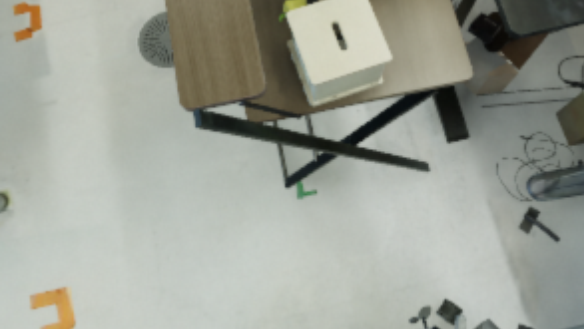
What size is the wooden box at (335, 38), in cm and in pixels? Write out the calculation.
Real span ≈ 18.2 cm
Opposite edges: (322, 0), (354, 93)
Span in the image = sqrt((354 - 322)^2 + (93 - 0)^2) = 98 px
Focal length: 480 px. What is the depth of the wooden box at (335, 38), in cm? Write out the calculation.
Distance = focal length * real span / span in the image = 480 * 18.2 / 98 = 89.1 cm
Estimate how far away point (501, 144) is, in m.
1.614
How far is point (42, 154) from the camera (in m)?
1.682
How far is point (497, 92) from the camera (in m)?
1.655
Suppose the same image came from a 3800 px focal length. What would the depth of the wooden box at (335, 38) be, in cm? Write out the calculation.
Distance = focal length * real span / span in the image = 3800 * 18.2 / 98 = 705.7 cm
